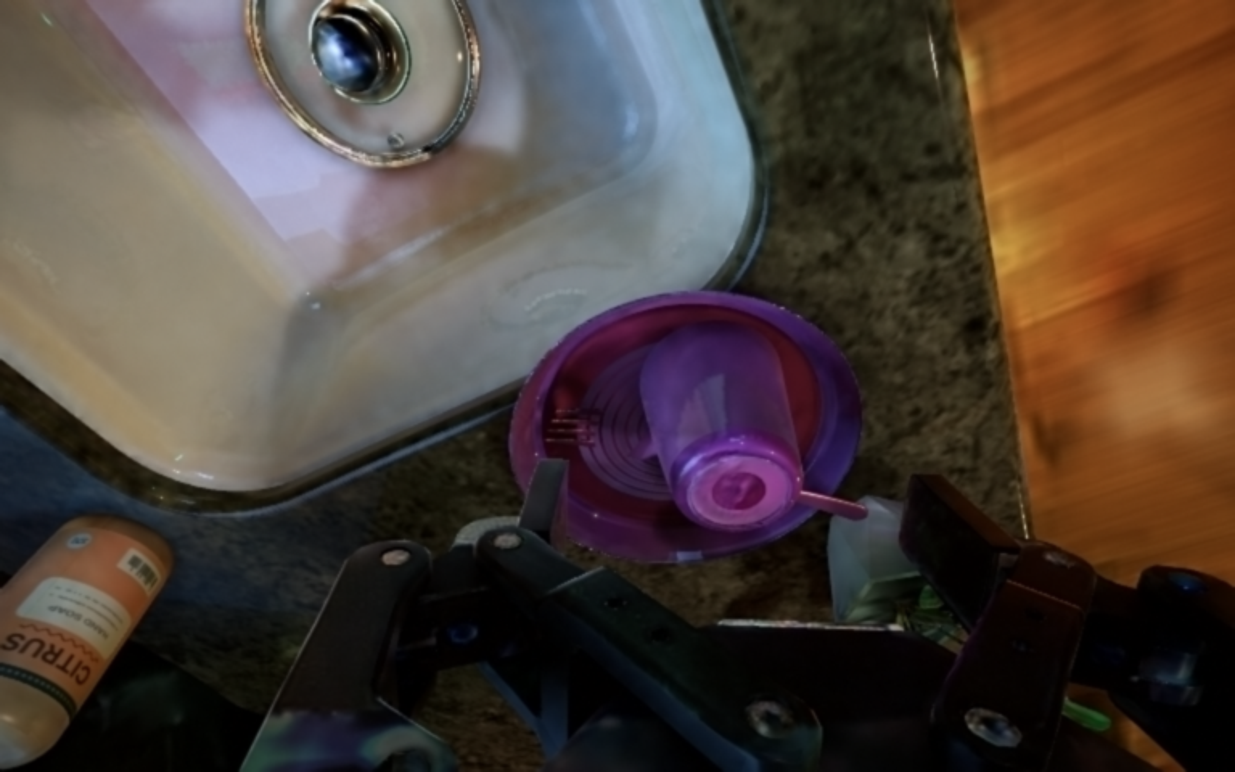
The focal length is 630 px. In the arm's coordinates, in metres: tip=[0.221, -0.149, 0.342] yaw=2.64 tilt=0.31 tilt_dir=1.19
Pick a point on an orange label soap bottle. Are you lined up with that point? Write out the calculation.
Orange label soap bottle: at (86, 581)
Spot straight below the gripper: (648, 155)
Gap right in the image ≈ -0.315 m
Gap up in the image ≈ -0.175 m
Image right, in the arm's axes = (cos(yaw), sin(yaw)) = (cos(2.64), sin(2.64)) = (-0.877, 0.481)
Image up, in the arm's axes = (-sin(yaw), cos(yaw)) = (-0.481, -0.877)
Move = gap right · image right + gap up · image up = -0.315 · (-0.877, 0.481) + (-0.175) · (-0.481, -0.877) = (0.360, 0.002) m
Goal = tip + move = (0.221, -0.149) + (0.360, 0.002) = (0.581, -0.147) m
Length of the move = √(0.360² + 0.002²) = 0.360 m
Lined up (within 0.02 m)? 0.360 ≥ 0.02, so no
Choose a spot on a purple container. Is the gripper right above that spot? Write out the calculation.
Purple container: at (724, 399)
Spot straight below the gripper: (648, 155)
Gap right in the image ≈ 0.019 m
Gap up in the image ≈ -0.036 m
Image right, in the arm's axes = (cos(yaw), sin(yaw)) = (cos(2.64), sin(2.64)) = (-0.877, 0.481)
Image up, in the arm's axes = (-sin(yaw), cos(yaw)) = (-0.481, -0.877)
Move = gap right · image right + gap up · image up = 0.019 · (-0.877, 0.481) + (-0.036) · (-0.481, -0.877) = (0.001, 0.041) m
Goal = tip + move = (0.221, -0.149) + (0.001, 0.041) = (0.222, -0.108) m
Length of the move = √(0.001² + 0.041²) = 0.041 m
Lined up (within 0.02 m)? 0.041 ≥ 0.02, so no
